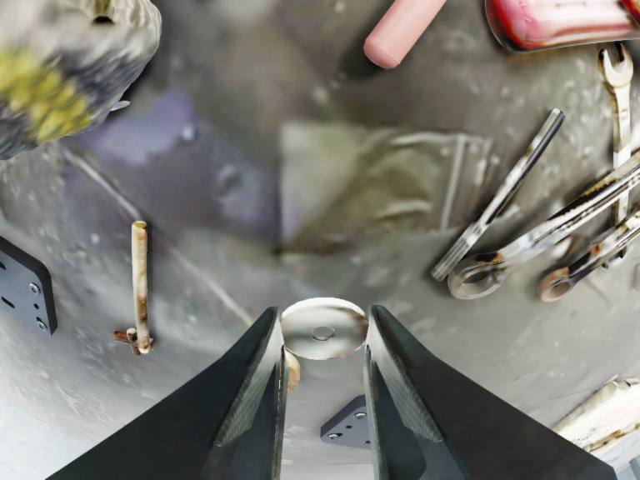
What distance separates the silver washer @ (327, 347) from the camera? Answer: Maybe 10.0 centimeters.
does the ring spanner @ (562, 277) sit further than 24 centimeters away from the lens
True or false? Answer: False.
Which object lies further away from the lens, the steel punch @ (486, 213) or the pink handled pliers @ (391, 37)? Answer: I'd go with the steel punch.
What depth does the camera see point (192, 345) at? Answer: Its depth is about 17.8 centimeters.
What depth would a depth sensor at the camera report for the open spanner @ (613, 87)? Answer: Close to 9.2 centimeters.
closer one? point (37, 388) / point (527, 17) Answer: That would be point (527, 17).
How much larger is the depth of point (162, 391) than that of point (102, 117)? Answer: Point (162, 391) is farther by 11.5 centimeters.
